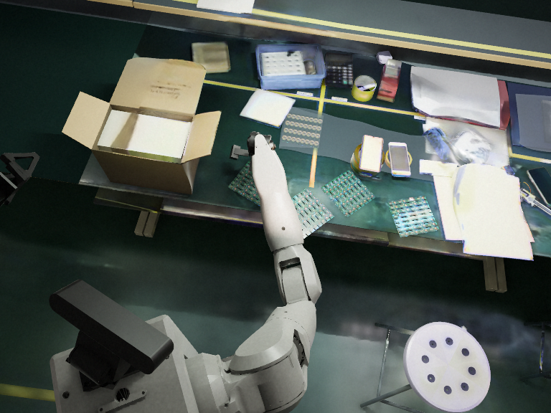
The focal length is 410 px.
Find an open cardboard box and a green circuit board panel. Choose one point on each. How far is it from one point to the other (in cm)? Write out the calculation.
Open cardboard box: at (176, 100), depth ≈ 129.7 cm
Green circuit board panel: at (304, 219), depth ≈ 134.8 cm
Offset across the image ≈ 55.3 cm
Depth offset = 134.8 - 129.7 = 5.1 cm
Distance = sqrt(offset across the image^2 + depth offset^2) = sqrt(55.3^2 + 5.1^2) = 55.5 cm
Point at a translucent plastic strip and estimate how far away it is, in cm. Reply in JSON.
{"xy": [315, 135], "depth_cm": 149.9}
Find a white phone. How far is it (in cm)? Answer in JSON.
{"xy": [399, 165], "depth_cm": 143.8}
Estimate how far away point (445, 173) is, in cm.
145.4
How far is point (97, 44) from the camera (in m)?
1.663
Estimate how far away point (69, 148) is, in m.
1.429
